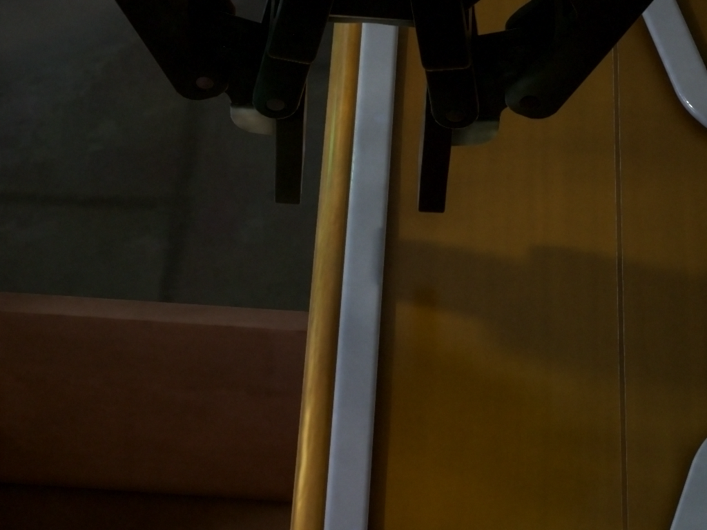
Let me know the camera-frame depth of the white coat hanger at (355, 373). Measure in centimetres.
Approximately 59.6 cm
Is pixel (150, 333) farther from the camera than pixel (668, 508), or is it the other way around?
Pixel (150, 333)
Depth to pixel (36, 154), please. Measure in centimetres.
Approximately 179.6 cm
